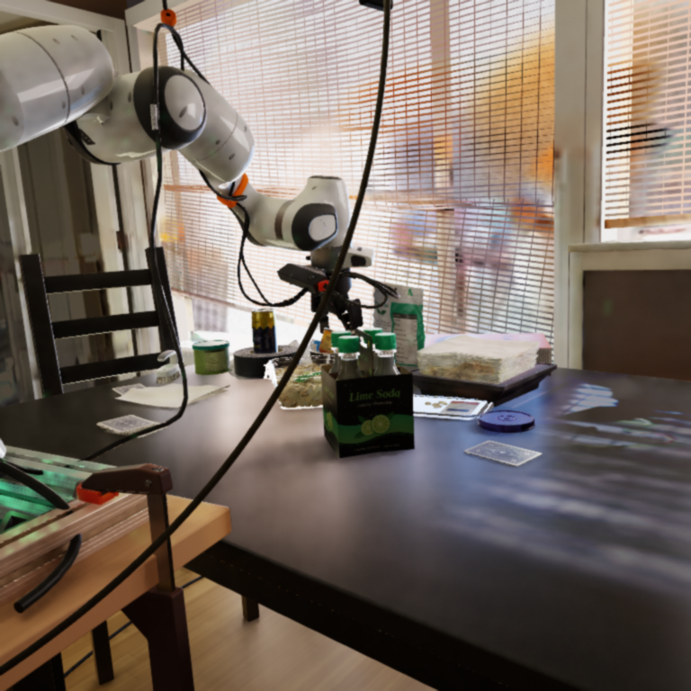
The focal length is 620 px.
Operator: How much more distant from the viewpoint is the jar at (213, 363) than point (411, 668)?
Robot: 882 mm
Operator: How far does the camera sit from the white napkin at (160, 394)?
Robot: 1272 mm
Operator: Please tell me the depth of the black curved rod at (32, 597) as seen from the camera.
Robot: 460 mm
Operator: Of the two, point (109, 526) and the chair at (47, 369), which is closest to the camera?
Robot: point (109, 526)
